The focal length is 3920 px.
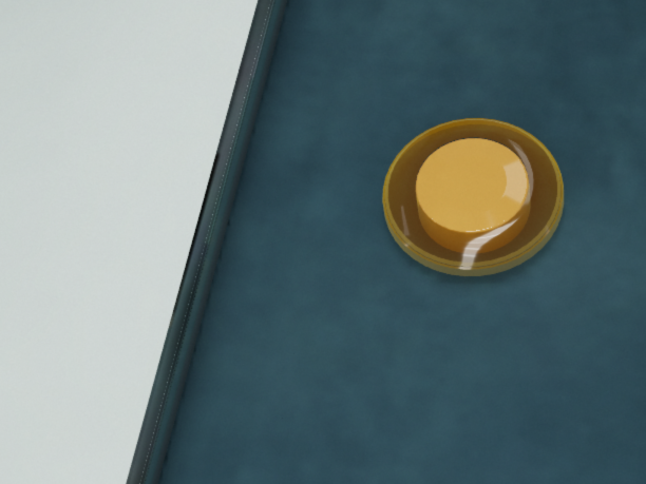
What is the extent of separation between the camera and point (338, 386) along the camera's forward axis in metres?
0.642

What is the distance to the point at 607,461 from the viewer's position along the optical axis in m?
0.630

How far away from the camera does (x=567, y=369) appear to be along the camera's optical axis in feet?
2.099

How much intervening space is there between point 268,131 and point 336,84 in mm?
15

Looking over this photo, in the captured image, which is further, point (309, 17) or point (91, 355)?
point (309, 17)

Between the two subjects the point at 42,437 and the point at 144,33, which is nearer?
the point at 42,437

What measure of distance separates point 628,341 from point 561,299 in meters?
0.014

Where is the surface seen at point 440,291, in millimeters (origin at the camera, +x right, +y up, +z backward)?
(19, -8, -650)

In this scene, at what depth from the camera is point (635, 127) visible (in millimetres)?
664

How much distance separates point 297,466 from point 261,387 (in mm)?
16

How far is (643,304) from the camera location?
64.5cm

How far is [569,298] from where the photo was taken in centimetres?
64.7

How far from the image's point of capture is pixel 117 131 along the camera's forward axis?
66.1 centimetres

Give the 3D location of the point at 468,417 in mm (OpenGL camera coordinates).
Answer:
(24, -28, -637)

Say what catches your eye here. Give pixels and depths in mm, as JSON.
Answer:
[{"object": "orange whiteboard magnet", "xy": [478, 228], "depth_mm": 648}]

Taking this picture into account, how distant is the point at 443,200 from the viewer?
651 millimetres

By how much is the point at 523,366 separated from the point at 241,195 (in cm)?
5.9
